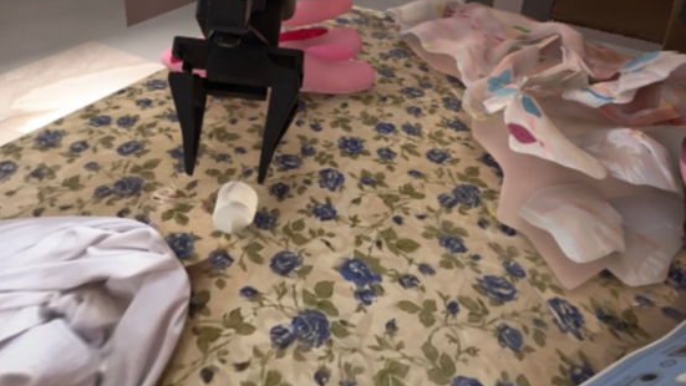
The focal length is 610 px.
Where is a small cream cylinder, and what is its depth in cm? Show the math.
Location: (233, 218)
Endpoints: (228, 233), (242, 182)
Size in pixels = √((242 − 228)² + (233 − 182)²) = 53 px
True size ≈ 4.2 cm
Distance = focal length × true size / size in pixels = 610 × 4.2 / 53 = 48.3 cm
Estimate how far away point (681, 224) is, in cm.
48.4
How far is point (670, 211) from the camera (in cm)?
51.4
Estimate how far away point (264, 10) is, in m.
0.482
